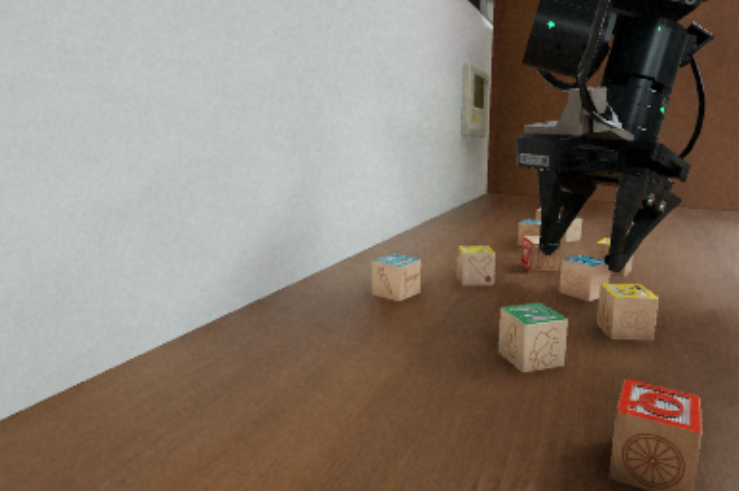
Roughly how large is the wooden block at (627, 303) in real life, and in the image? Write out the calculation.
Physical size ≈ 3.9 cm
Edge pixels: (625, 339), (629, 284)
Apparent size = sqrt((629 - 625)^2 + (339 - 284)^2) = 55 px
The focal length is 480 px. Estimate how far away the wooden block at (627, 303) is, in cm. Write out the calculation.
Depth = focal length * physical size / apparent size = 480 * 3.9 / 55 = 34.0 cm
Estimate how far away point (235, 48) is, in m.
0.33
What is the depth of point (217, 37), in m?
0.32
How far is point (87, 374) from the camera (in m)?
0.25
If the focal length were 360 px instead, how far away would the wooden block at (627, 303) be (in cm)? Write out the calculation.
Depth = focal length * physical size / apparent size = 360 * 3.9 / 55 = 25.5 cm
